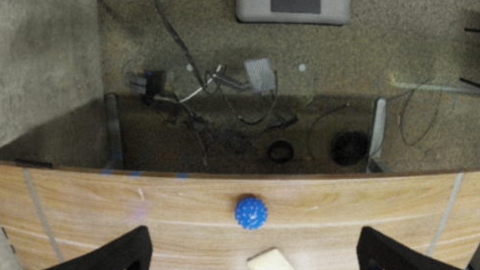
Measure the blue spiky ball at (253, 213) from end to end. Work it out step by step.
Actual size ≈ 5.9 cm
Edges: (235, 213), (266, 213)
Apparent size = 266 - 235 = 31 px
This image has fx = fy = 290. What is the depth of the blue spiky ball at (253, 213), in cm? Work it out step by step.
Depth = focal length · actual size / apparent size = 290 · 5.9 / 31 = 55.2 cm
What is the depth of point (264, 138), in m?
1.451
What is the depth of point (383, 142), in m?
1.448
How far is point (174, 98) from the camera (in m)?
1.384
